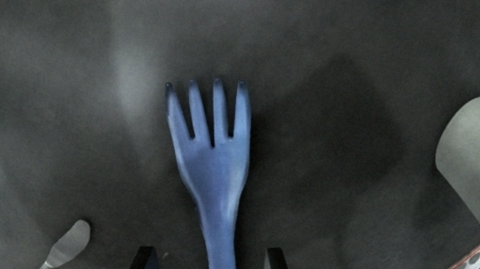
1. Figure out if the end effector must move up or down in its own image frame to point at the blue utensil near (200, 170). Reply in plain English.
Needs to go up.
2. Which direction along each gripper axis, and how far, to get the fingertips on pixel (111, 167)? Reply in plain English.
Travel 46 millimeters left, 38 millimeters up and 16 millimeters forward.
3. What is the lateral distance, with direction, from the gripper tips to the blue utensil near (200, 170)? Reply in plain English.
From here, 4 millimeters left.
4. What planar move lines the claw up with pixel (149, 129), no forward motion? Reply in plain English.
The move is 24 millimeters left and 57 millimeters up.
5. What's the distance from the claw tips to the thin utensil near (75, 238)? Reply in plain English.
The thin utensil near (75, 238) is 102 millimeters away.
6. What's the distance from my viewpoint to the blue utensil near (200, 170)? Reply in plain English.
Estimated at 102 millimeters.
